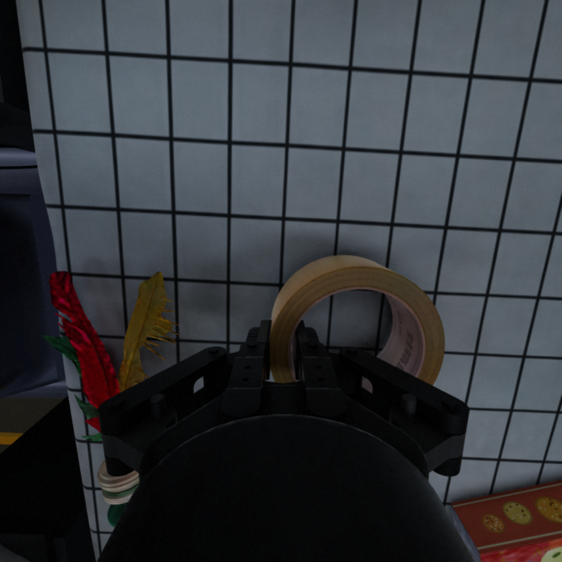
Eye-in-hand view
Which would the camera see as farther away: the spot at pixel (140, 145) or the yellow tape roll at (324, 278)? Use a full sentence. Seen from the camera, of the spot at pixel (140, 145) and the yellow tape roll at (324, 278) the further one is the spot at pixel (140, 145).
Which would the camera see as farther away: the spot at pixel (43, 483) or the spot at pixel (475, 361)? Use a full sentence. Seen from the camera, of the spot at pixel (43, 483) and the spot at pixel (475, 361) the further one is the spot at pixel (43, 483).
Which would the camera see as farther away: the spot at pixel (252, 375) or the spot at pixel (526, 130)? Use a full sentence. Seen from the camera, of the spot at pixel (252, 375) and the spot at pixel (526, 130) the further one is the spot at pixel (526, 130).
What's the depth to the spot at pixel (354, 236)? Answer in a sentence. The distance from the camera to the spot at pixel (354, 236) comes out to 21.3 cm.
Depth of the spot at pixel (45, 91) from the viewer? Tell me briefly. The depth of the spot at pixel (45, 91) is 19.2 cm.
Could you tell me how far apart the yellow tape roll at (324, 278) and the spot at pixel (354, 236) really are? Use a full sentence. A straight line from the yellow tape roll at (324, 278) to the spot at pixel (354, 236) would be 6.9 cm long.
